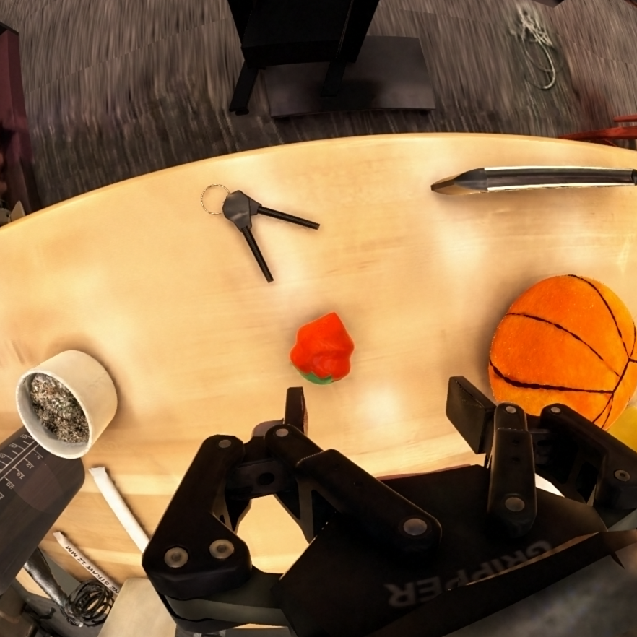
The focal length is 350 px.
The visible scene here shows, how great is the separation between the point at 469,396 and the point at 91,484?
0.374m

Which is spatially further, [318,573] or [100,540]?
[100,540]

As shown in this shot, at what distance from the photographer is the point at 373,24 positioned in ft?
3.220

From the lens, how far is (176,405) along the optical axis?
273 mm

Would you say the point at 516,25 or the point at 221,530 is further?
the point at 516,25

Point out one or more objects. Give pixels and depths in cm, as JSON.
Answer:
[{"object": "white cylindrical container", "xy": [74, 420], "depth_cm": 23.0}, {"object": "white tall cup", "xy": [144, 631], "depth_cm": 25.3}, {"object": "black spirit level", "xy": [477, 179], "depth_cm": 20.3}, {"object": "white stick", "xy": [116, 503], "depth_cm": 28.4}]

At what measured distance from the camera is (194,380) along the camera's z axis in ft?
0.880

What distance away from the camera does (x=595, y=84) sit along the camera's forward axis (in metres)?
1.040

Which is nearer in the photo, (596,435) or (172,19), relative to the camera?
(596,435)

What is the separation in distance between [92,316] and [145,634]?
1.201ft

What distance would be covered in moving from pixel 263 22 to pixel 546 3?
0.616 metres

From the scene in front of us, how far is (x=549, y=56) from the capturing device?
3.315 feet

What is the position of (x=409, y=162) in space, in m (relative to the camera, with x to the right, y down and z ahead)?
(0.069, -0.116, 0.238)

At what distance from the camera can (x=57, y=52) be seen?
0.895 metres

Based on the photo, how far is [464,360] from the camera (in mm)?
281

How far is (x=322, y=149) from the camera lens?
0.761ft

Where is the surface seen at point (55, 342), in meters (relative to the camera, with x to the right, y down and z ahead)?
(-0.234, 0.023, 0.252)

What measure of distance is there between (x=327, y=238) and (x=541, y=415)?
18.4 cm
